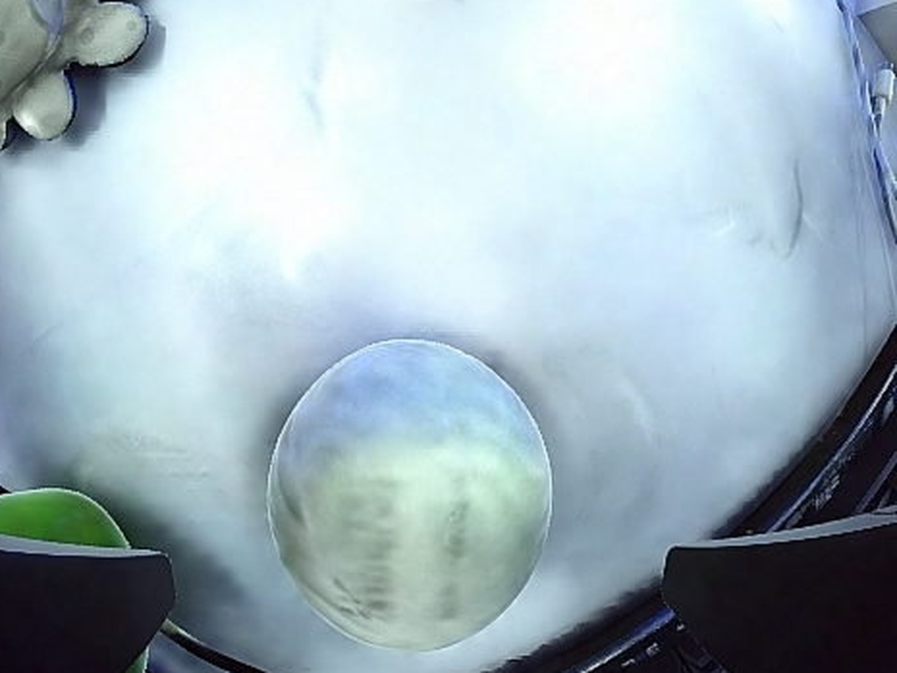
Depth of the white ovoid from the viewer? -> 2.6 inches
What is the Euclidean distance from the gripper fingertips to the spot at (762, 240)? -> 5.4 inches
What horizontal-and-vertical displacement aligns the gripper with the white ovoid? -> 0.3 inches left, then 1.0 inches up
